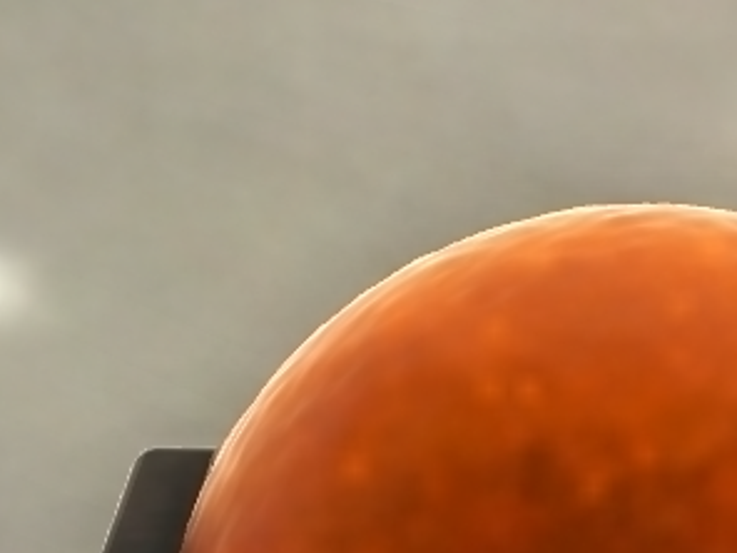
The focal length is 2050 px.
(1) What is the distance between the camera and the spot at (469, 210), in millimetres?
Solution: 198 millimetres
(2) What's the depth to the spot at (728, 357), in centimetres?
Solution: 12.9 centimetres
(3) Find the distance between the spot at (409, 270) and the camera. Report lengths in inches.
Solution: 5.8 inches
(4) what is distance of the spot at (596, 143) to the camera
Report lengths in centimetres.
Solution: 19.4 centimetres
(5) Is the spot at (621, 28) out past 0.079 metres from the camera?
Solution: yes
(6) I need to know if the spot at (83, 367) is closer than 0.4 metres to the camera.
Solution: yes
